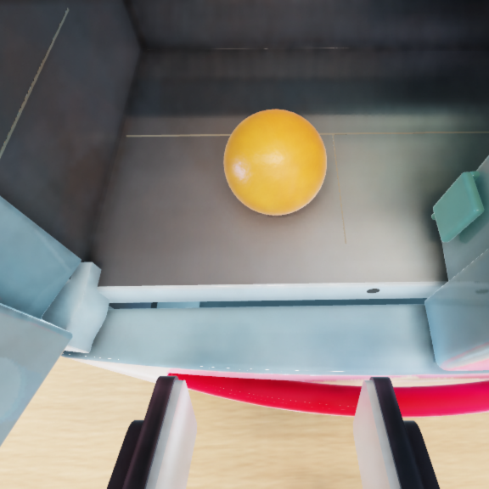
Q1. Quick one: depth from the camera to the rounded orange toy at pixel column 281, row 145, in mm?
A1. 141

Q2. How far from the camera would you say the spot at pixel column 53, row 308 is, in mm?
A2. 148

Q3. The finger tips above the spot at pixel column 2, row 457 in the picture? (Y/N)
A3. Y

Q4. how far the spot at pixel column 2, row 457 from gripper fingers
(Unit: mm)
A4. 360

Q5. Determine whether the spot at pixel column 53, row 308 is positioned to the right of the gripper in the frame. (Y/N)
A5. N

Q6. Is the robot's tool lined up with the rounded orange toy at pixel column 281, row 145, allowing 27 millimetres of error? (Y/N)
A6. N

